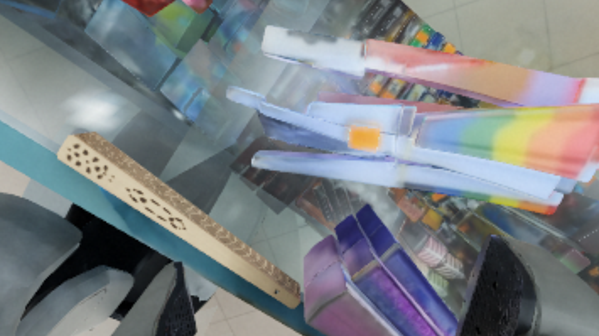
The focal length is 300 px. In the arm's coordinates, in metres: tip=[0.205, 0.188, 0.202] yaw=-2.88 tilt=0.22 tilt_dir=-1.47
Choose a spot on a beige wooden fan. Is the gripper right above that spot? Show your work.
Beige wooden fan: at (178, 213)
Where the gripper would land: (317, 177)
Error right in the picture ≈ -0.104 m
Error up in the picture ≈ -0.020 m
Picture right, in the arm's axes = (cos(yaw), sin(yaw)) = (cos(-2.88), sin(-2.88)) = (-0.966, -0.259)
Picture up, in the arm's axes = (-sin(yaw), cos(yaw)) = (0.259, -0.966)
Move = error right · picture right + error up · picture up = -0.104 · (-0.966, -0.259) + (-0.020) · (0.259, -0.966) = (0.095, 0.046) m
New position = tip + move = (0.205, 0.188) + (0.095, 0.046) = (0.300, 0.234) m
Length of the move = √(0.095² + 0.046²) = 0.106 m
Lined up (within 0.02 m)? 0.106 ≥ 0.02, so no
